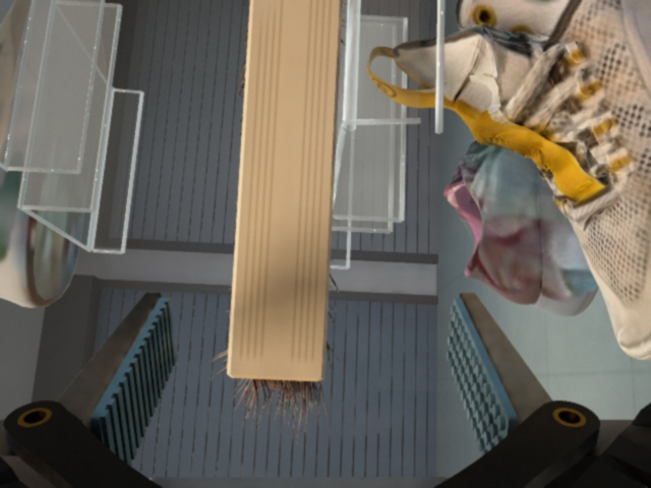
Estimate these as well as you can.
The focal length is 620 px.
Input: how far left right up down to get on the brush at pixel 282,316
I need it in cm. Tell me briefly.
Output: 1.0 cm to the left and 0.6 cm down, roughly.
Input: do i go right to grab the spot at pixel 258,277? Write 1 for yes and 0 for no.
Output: 0
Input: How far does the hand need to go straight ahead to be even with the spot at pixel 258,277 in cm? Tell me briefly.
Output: 1.2 cm more.
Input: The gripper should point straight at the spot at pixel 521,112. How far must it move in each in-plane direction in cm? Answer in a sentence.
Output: Move 8.8 cm to the right and 5.1 cm up to align with the spot at pixel 521,112.
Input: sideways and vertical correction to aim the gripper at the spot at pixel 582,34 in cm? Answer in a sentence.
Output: I'd say 10.6 cm to the right and 8.3 cm up.
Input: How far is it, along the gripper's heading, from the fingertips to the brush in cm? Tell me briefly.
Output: Roughly 0.6 cm.
